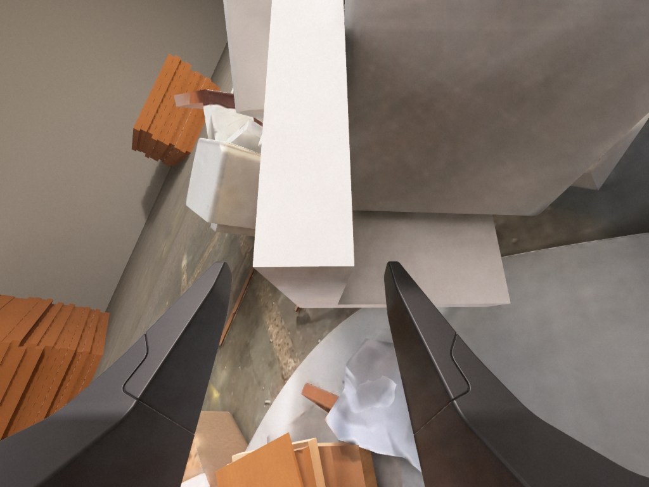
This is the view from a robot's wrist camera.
- What's farther from the viewpoint: the point at column 390, row 239 or the short orange-brown strip at column 318, row 394? Answer in a sentence.
- Seen from the camera, of the point at column 390, row 239 and the short orange-brown strip at column 318, row 394 the further one is the short orange-brown strip at column 318, row 394.
- Does the long orange-brown strip at column 240, row 299 fall at a range of less than 60 inches from the camera? (yes/no)
- yes
- How far is the point at column 407, row 448 from the short orange-brown strip at column 318, row 394 in inches? Answer in a sentence.
- The point at column 407, row 448 and the short orange-brown strip at column 318, row 394 sit about 6.1 inches from each other.
- Where along the depth axis is the point at column 372, row 205, counting from the camera in inches? Answer in a sentence.
- The point at column 372, row 205 lies at roughly 7.9 inches from the camera.
- Let me check the distance from the long orange-brown strip at column 240, row 299 to the point at column 375, row 483. (Unit: inches) Answer in a sentence.
- The 3D distance between the long orange-brown strip at column 240, row 299 and the point at column 375, row 483 comes to 20.3 inches.
- If you measured straight from the point at column 211, row 137 to the point at column 243, row 439 with a ruler, what would you get in inches? Answer in a sentence.
- Measured in 3D, the distance from the point at column 211, row 137 to the point at column 243, row 439 is 27.4 inches.
- Does the camera see the point at column 312, row 394 from a shorter distance than the point at column 375, row 483? (yes/no)
- no
